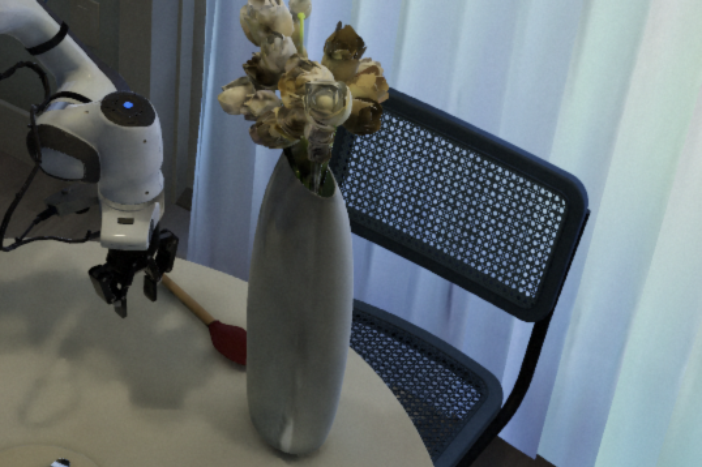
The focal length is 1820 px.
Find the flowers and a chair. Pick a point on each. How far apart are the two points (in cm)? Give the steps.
Flowers: at (291, 128), depth ~ 212.1 cm
Chair: at (497, 292), depth ~ 298.4 cm
Difference in the image plane ~ 38.6 cm
Depth difference = 298.4 - 212.1 = 86.3 cm
Total distance = sqrt(difference in the image plane**2 + depth difference**2) = sqrt(38.6**2 + 86.3**2) = 94.5 cm
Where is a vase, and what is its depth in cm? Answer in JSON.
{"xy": [296, 382], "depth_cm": 236.8}
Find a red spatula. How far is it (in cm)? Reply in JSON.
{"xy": [235, 343], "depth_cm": 262.9}
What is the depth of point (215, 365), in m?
2.615
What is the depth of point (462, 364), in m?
3.084
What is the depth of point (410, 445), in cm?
252.2
